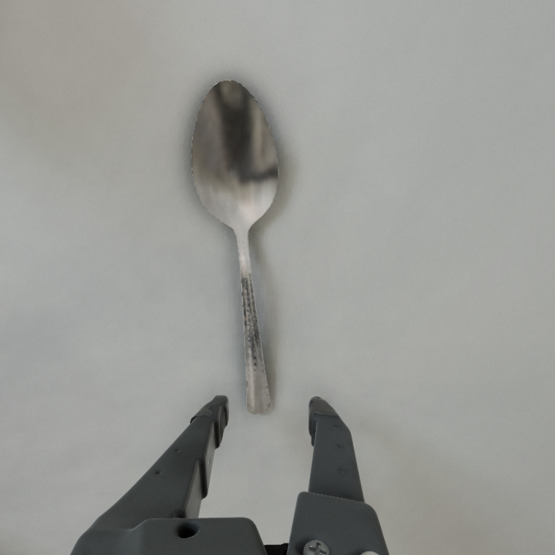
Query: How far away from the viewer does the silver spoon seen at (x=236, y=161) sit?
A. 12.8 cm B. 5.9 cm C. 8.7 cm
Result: A
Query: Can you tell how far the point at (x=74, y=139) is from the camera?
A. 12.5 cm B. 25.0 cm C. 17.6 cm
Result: A
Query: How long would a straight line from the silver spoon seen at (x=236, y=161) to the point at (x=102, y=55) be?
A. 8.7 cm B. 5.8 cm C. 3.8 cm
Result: B
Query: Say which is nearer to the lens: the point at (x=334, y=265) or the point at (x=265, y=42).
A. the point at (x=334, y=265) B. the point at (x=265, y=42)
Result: B
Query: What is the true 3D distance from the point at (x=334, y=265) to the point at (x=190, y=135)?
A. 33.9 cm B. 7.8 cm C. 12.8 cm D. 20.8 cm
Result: B
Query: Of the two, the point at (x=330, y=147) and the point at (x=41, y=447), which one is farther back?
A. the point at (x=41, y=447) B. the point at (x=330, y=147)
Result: A
